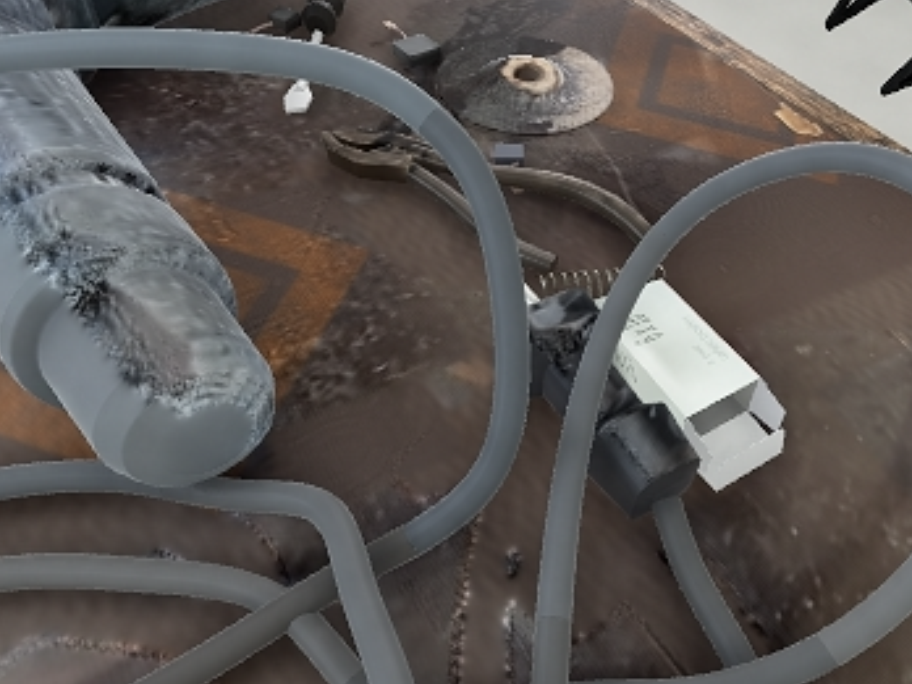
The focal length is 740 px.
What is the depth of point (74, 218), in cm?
18.4
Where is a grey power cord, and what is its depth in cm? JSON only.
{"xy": [546, 352], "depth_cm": 21.6}
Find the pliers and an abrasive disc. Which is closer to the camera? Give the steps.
Pliers: pixel (389, 161), depth ≈ 29.1 cm
Abrasive disc: pixel (486, 93), depth ≈ 33.7 cm
Compare the depths: 29.1 < 33.7
Closer: pliers
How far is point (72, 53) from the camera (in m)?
0.173
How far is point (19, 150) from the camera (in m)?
0.194
